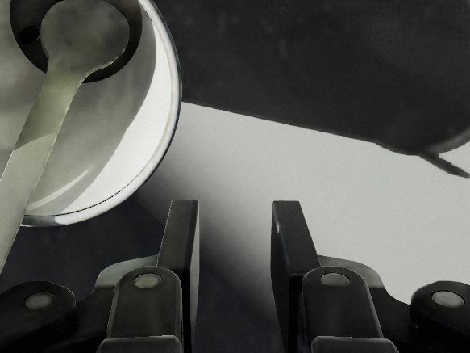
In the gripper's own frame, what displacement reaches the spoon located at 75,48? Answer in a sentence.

Shift 0.065 m to the left, 0.035 m up and 0.107 m forward.

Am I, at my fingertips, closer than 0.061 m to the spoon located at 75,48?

Nope.

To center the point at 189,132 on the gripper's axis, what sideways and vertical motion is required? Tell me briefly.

It's 0.019 m to the left and 0.013 m down.

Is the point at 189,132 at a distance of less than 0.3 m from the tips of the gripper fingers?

Yep.

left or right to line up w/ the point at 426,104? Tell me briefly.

Right for the point at 426,104.

